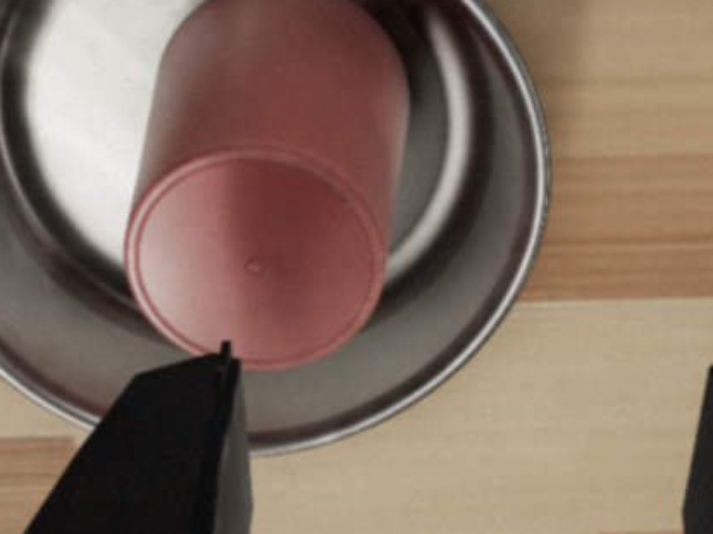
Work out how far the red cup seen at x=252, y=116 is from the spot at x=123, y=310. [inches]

about 3.0 inches

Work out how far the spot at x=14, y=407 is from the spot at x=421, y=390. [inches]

about 3.5 inches

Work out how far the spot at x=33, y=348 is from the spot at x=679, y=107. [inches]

about 4.5 inches

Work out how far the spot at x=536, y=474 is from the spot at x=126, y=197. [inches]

about 4.0 inches

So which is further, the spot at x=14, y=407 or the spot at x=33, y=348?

the spot at x=14, y=407

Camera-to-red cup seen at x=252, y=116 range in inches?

about 5.1 inches

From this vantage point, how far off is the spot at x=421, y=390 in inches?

about 6.9 inches

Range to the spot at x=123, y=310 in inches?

about 7.7 inches

